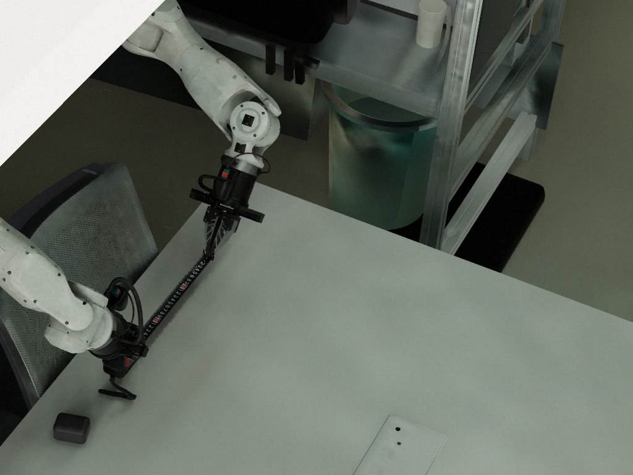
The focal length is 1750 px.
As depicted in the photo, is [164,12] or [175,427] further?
[164,12]

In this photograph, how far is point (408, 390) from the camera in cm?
322.5

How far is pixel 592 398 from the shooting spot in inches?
127.71

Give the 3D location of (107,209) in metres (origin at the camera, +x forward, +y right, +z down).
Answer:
(3.328, -0.398, -0.054)

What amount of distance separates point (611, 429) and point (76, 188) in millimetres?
1086

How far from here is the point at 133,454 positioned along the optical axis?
306.5 cm

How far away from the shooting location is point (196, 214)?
139.14 inches

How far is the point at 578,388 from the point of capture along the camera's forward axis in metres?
3.261

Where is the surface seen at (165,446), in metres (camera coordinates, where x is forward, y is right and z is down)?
(3.084, -0.267, 0.368)

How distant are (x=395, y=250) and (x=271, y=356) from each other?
39.3 centimetres

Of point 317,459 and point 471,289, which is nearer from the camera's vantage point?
point 317,459

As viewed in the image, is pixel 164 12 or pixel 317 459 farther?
pixel 164 12

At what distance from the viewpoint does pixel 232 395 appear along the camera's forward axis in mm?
3184

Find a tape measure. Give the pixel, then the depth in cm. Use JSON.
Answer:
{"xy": [148, 329], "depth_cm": 313.7}

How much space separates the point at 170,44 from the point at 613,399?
1069mm

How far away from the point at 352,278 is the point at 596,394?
53.0 cm

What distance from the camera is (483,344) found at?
332.6 centimetres

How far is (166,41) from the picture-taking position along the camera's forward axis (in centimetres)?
333.1
